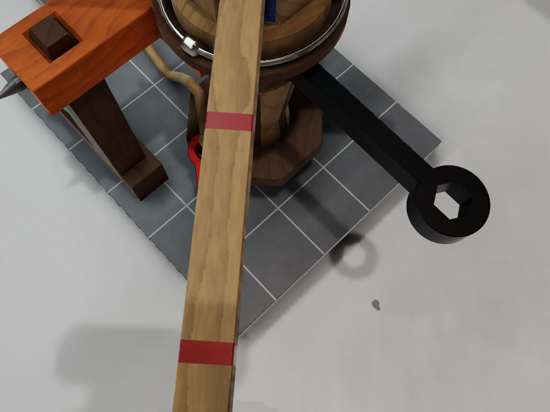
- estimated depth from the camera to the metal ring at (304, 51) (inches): 6
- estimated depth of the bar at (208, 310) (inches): 4
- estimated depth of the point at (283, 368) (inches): 9
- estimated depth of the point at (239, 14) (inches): 5
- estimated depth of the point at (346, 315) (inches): 10
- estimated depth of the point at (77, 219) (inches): 10
